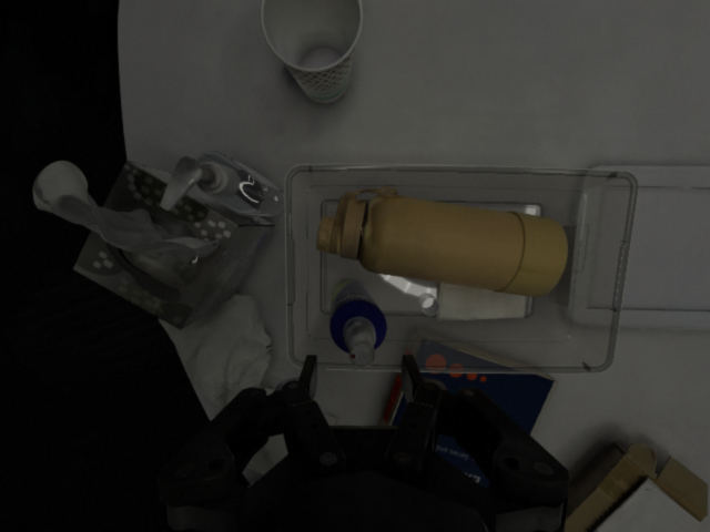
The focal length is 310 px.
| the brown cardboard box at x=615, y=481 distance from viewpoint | 15.4 inches |
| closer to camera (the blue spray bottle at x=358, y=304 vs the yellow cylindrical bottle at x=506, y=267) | the blue spray bottle |
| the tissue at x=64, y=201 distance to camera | 8.5 inches |
